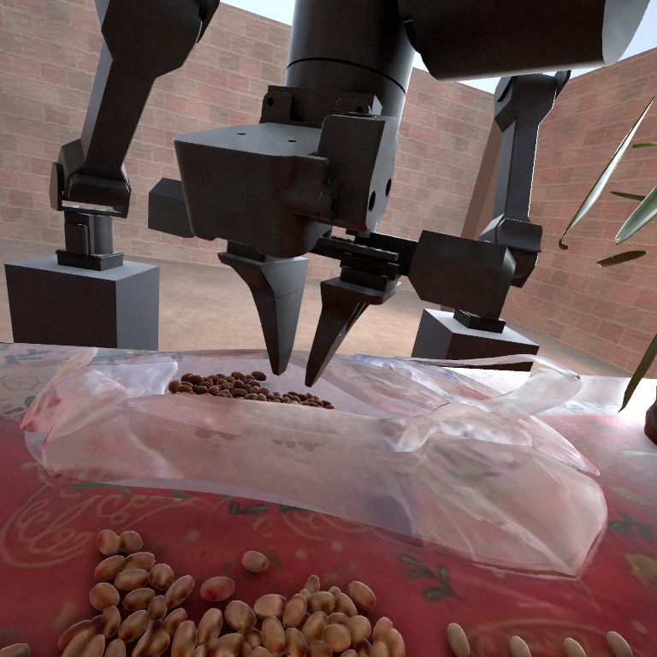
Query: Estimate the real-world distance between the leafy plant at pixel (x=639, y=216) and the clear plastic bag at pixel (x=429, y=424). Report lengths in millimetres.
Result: 159 mm
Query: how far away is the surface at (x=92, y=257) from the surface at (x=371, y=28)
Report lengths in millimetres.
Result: 499 mm
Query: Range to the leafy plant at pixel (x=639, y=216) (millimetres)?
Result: 183 mm
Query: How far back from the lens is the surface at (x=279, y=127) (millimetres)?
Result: 135 mm
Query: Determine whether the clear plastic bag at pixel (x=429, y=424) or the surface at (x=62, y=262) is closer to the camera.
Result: the clear plastic bag at pixel (x=429, y=424)
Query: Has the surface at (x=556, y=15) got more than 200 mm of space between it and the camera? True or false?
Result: false
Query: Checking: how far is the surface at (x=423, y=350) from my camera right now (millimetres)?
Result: 608 mm
